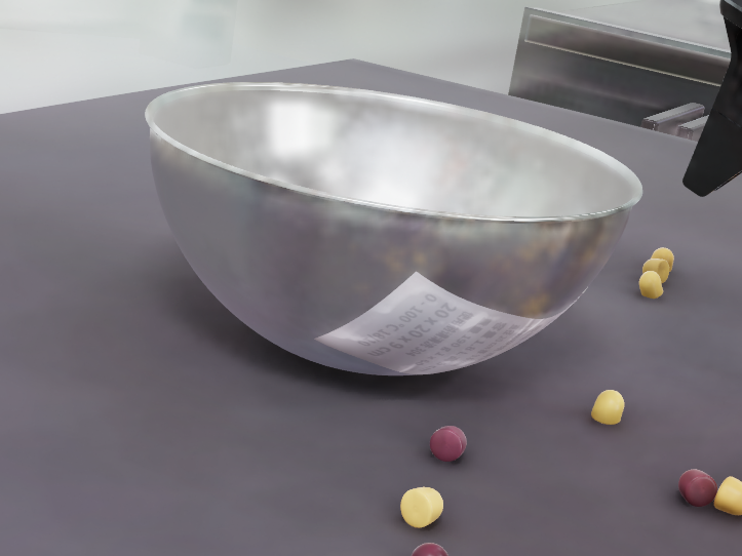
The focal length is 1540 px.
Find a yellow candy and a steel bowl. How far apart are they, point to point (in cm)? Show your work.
Yellow candy: pixel (425, 509), depth ≈ 52.1 cm
Steel bowl: pixel (458, 282), depth ≈ 57.2 cm
Offset in the image plane ≈ 8.2 cm
Depth offset = 57.2 − 52.1 = 5.1 cm
Distance = √(offset in the image plane² + depth offset²) = √(8.2² + 5.1²) = 9.7 cm
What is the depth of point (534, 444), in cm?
60.8
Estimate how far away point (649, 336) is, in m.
0.76
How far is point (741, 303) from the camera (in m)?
0.83
